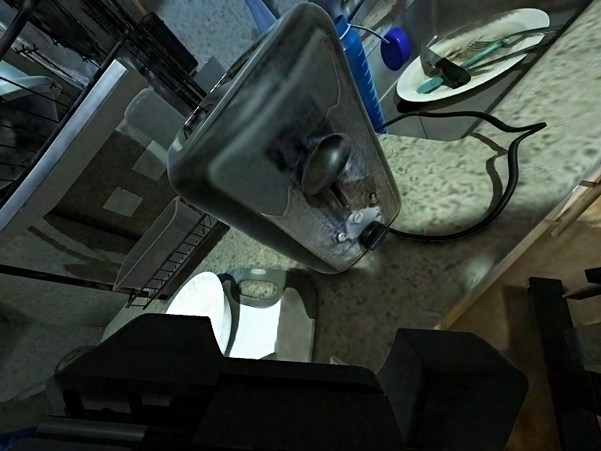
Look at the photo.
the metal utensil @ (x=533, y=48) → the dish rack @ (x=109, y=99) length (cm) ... 73.5
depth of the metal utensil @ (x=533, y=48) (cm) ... 33.6
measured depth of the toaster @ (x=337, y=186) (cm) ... 12.7
